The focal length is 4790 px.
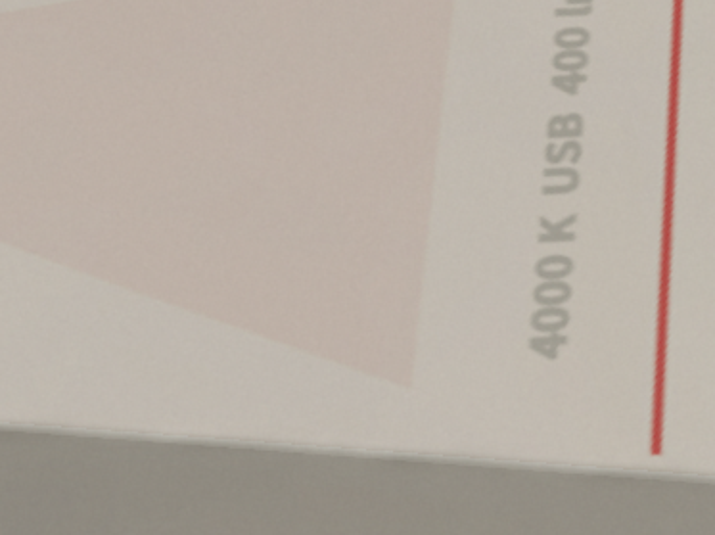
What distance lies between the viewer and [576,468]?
0.548 m

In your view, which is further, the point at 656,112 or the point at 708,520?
the point at 656,112

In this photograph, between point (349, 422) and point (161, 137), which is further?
point (161, 137)

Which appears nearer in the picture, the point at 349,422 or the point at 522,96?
the point at 349,422

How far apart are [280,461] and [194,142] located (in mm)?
53

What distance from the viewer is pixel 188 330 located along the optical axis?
564mm

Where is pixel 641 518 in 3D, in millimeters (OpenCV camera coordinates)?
(33, 29, 551)

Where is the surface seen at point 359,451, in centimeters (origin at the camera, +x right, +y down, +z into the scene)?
(0.0, 2.1, 55.0)

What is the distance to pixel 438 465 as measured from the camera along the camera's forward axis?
0.550 metres

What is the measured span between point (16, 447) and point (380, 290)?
48 mm

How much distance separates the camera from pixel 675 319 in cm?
56.4

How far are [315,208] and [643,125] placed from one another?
1.68 inches

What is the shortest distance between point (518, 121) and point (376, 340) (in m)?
0.042

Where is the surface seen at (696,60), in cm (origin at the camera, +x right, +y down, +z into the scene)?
(4.2, -2.6, 59.7)

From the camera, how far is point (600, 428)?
0.551 meters

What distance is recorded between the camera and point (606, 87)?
1.949ft

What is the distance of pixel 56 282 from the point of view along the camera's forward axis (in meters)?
0.570

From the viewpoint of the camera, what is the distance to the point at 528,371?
1.832ft

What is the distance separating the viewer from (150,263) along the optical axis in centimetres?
57.2

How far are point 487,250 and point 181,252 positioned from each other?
3.7cm

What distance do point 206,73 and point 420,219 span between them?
38 mm
